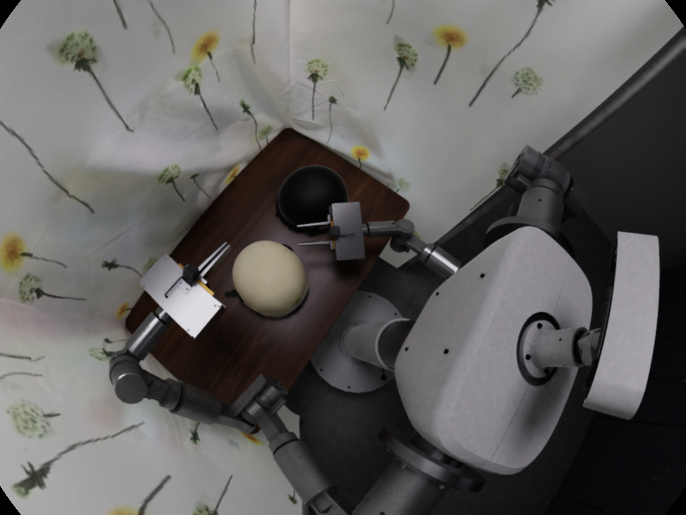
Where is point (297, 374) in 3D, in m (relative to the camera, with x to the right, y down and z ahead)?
(-0.142, 0.367, 0.834)

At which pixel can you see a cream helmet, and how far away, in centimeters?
(284, 277), 76.4 centimeters

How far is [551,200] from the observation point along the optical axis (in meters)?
0.420

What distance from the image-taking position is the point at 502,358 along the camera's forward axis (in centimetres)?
26.3

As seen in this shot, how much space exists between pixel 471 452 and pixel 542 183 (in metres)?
0.486

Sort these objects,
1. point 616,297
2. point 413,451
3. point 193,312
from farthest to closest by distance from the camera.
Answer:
point 193,312, point 413,451, point 616,297

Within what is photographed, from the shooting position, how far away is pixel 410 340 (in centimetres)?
45.0

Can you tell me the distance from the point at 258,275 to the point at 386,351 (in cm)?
39.3

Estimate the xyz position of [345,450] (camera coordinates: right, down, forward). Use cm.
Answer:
(1.4, 114.6, 141.6)

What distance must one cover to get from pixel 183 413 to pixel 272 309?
40.4cm

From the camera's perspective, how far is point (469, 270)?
39.7 centimetres

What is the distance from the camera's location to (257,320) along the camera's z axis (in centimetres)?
86.1

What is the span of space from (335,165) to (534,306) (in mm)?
909

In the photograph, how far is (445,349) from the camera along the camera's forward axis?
313 mm

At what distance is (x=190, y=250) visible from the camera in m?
0.885

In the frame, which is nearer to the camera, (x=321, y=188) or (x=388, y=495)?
(x=388, y=495)

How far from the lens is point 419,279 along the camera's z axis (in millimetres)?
1770

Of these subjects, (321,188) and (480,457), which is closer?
(480,457)
